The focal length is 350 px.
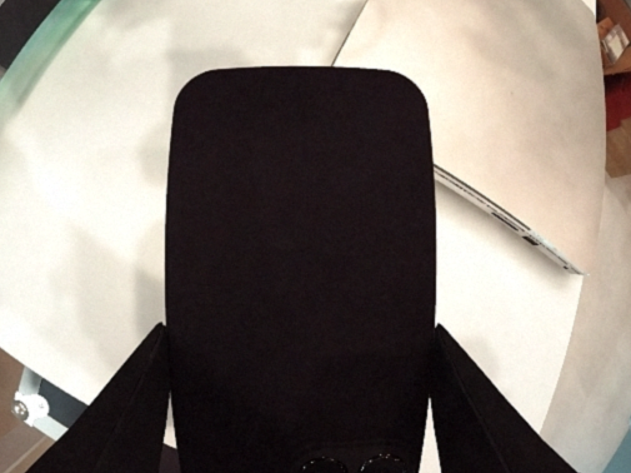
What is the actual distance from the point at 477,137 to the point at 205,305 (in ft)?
0.564

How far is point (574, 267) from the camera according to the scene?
0.195m

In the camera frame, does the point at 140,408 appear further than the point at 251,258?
No

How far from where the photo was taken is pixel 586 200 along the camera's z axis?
0.660 feet

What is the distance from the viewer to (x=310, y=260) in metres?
0.095

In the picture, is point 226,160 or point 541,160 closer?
point 226,160

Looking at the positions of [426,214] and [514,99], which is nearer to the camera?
[426,214]

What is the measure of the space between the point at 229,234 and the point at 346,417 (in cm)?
6.3

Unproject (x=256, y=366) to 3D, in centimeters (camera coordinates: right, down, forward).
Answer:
(-1.6, 3.6, 9.2)

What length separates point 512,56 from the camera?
198 millimetres

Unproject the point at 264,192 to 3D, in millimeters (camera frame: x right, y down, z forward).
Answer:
(-14, -12, 95)

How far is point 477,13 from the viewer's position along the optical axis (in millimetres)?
196

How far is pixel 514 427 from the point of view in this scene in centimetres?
6.3

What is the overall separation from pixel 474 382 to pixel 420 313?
2.6cm

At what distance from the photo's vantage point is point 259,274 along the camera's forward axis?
0.094 meters

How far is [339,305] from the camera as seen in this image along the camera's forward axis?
0.094 m

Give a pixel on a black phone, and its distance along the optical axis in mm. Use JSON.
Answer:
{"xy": [278, 317], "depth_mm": 93}

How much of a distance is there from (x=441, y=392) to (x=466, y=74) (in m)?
0.183
